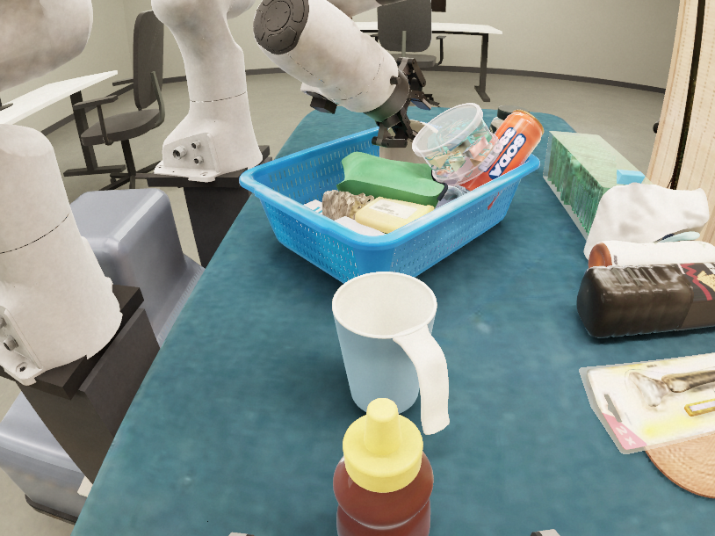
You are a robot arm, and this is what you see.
How far does the light blue cup at pixel (400,329) lie from the point of view of this shot, in cm? Round it.

The camera is separated from the light blue cup at pixel (400,329) by 41 cm.

How far does the dark bottle at pixel (607,304) lie from the point of view of this shot, in cm? Round it.

The camera is separated from the dark bottle at pixel (607,304) by 41 cm.

How far does the blue basket at pixel (431,229) lie from the point of view of this shot, in cm? Round it.

The camera is separated from the blue basket at pixel (431,229) by 50 cm.

